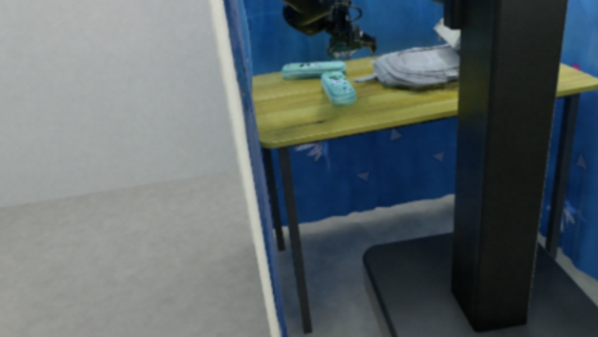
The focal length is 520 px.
range pixel (x=440, y=135) to the grey backpack located at (x=416, y=64): 0.57 metres.
farther item, pixel (x=12, y=62) vs the mint-green floral pencil case located at (x=340, y=93): Pixel (x=12, y=62).
depth diff pixel (x=217, y=77) - the grey backpack located at (x=416, y=64): 0.94 metres.
sensor-to-pixel (x=208, y=175) distance: 2.85 metres.
pixel (x=68, y=212) camera depth: 2.66 metres.
